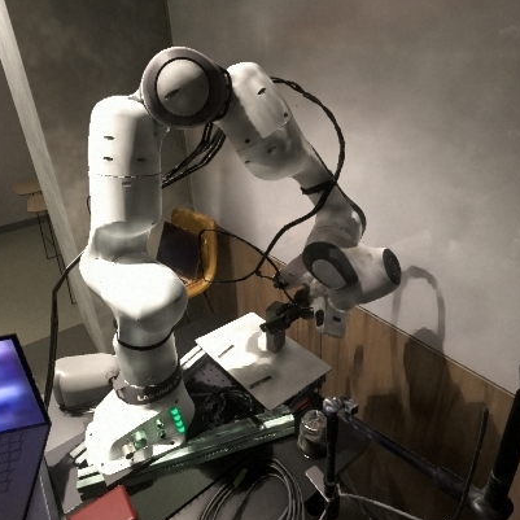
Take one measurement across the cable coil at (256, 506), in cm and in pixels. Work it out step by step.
Real size ≈ 18.1 cm
Edges: (203, 506), (304, 506)
Size in pixels = 304 − 203 = 101 px
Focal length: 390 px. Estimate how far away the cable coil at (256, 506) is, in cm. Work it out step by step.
Distance from the camera = focal length × real size ÷ size in pixels = 390 × 18.1 ÷ 101 = 69.9 cm
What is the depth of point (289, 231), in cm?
138.4
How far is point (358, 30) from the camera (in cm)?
91.5
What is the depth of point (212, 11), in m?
1.366
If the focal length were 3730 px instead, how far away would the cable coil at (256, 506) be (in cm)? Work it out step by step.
Distance from the camera = focal length × real size ÷ size in pixels = 3730 × 18.1 ÷ 101 = 668.4 cm
